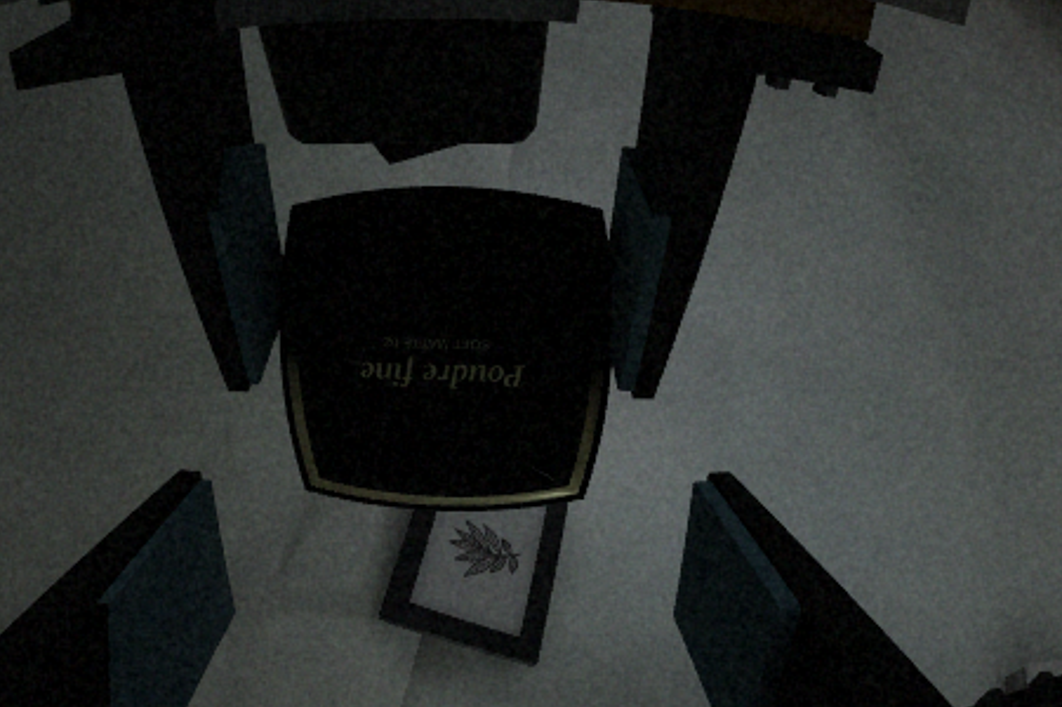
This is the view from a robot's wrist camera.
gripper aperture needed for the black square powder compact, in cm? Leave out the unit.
6.8
